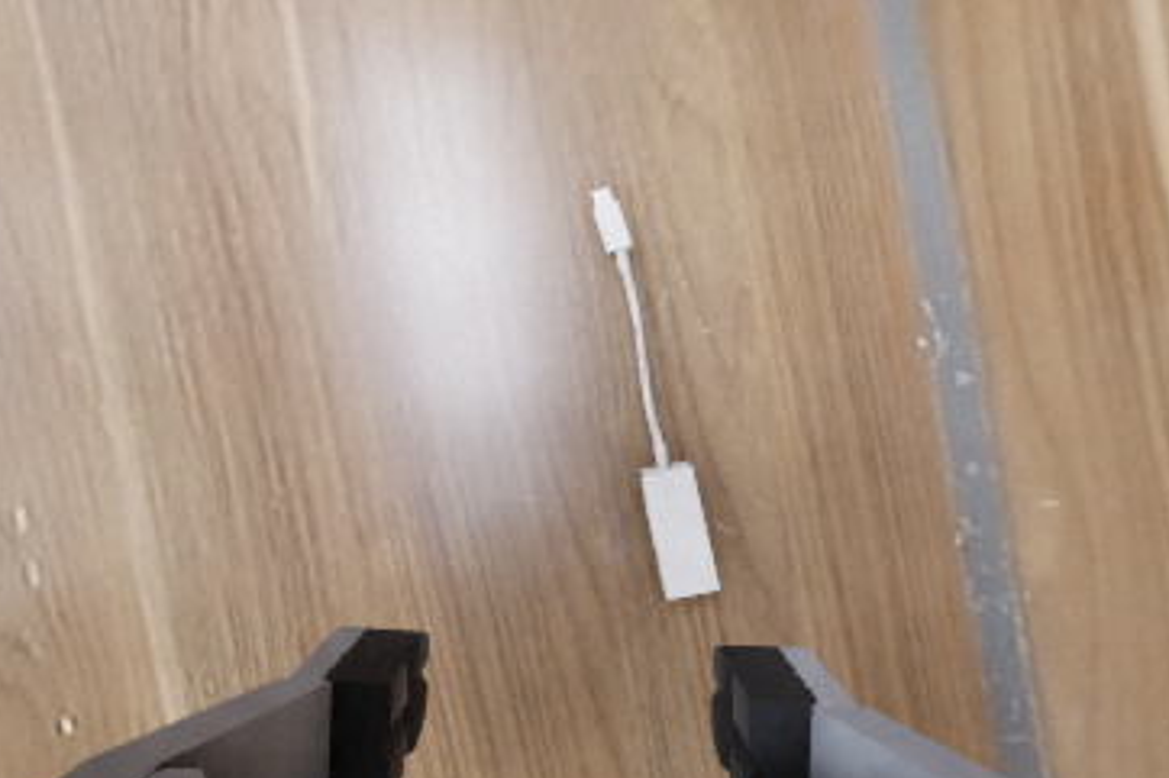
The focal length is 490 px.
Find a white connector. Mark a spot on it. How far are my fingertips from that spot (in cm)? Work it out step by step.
Where the fingertips would meet: at (569, 676), depth ≈ 8.5 cm
White connector: at (673, 518), depth ≈ 19.1 cm
Ahead = object depth - fingertip depth = 19.1 - 8.5 = 10.6 cm
Right of the fingertips ≈ 4.1 cm
Down from the fingertips ≈ 0.2 cm
Total distance = sqrt(ahead^2 + right^2 + down^2) = sqrt(10.6^2 + 4.1^2 + 0.2^2) = 11.4 cm
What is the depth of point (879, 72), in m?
0.20
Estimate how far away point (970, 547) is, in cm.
20.4
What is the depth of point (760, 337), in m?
0.20
